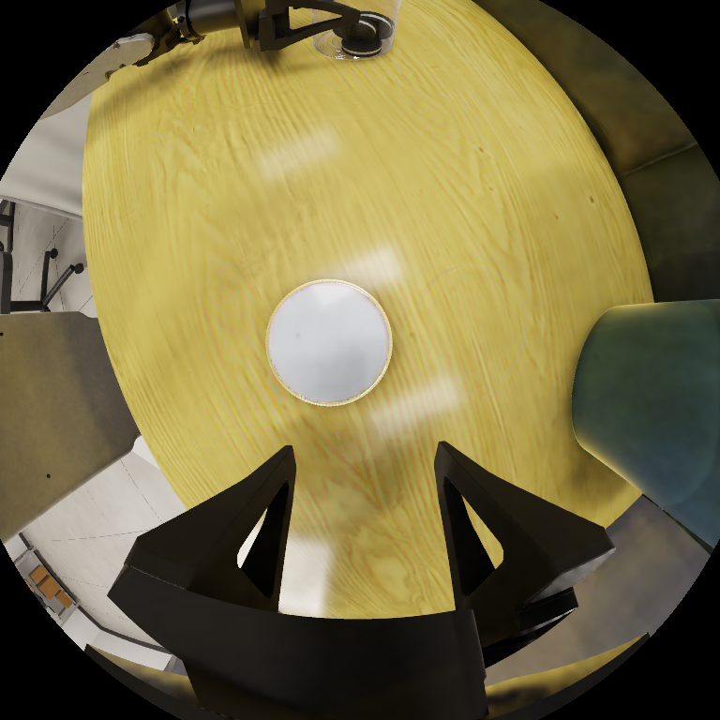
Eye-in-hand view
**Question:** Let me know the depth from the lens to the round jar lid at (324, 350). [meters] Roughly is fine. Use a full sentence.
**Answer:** The z-distance from the camera to the round jar lid at (324, 350) is 0.18m.

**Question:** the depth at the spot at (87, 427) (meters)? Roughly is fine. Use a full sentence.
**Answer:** The spot at (87, 427) is at a depth of 0.18m.

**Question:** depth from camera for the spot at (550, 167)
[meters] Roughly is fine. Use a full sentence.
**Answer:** The z-distance from the camera to the spot at (550, 167) is 0.18m.

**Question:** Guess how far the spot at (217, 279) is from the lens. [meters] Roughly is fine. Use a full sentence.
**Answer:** From the lens, the spot at (217, 279) is about 0.19m away.

